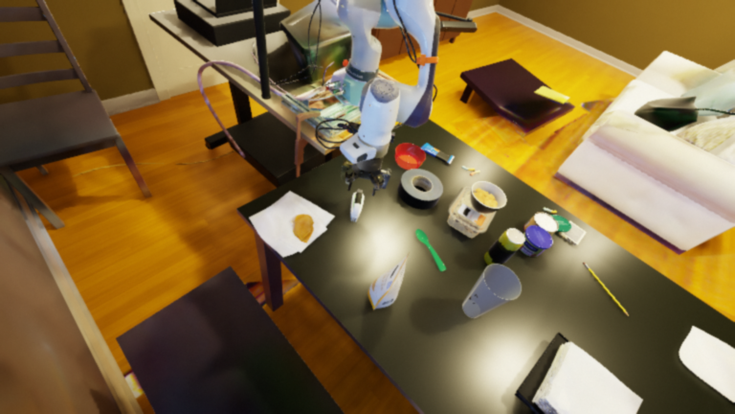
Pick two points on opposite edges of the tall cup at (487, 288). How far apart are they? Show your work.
Real size ≈ 8.8 cm
Edges: (481, 275), (497, 307)
Size in the image = √((497 - 481)² + (307 - 275)²) = 36 px
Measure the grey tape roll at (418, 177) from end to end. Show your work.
Real size ≈ 14.7 cm
Edges: (401, 179), (439, 198)
Size in the image = √((439 - 401)² + (198 - 179)²) = 42 px
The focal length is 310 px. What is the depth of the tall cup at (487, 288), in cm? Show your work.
Distance from the camera = focal length · real size / size in the image = 310 · 8.8 / 36 = 75.8 cm
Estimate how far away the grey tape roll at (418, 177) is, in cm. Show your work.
Distance from the camera = focal length · real size / size in the image = 310 · 14.7 / 42 = 108.5 cm
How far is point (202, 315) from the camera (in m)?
1.016
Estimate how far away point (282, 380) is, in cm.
93.9
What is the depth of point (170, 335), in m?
0.963
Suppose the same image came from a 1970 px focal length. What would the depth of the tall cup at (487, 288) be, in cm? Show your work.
Distance from the camera = focal length · real size / size in the image = 1970 · 8.8 / 36 = 481.6 cm
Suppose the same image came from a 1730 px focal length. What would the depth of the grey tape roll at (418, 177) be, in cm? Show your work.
Distance from the camera = focal length · real size / size in the image = 1730 · 14.7 / 42 = 605.5 cm
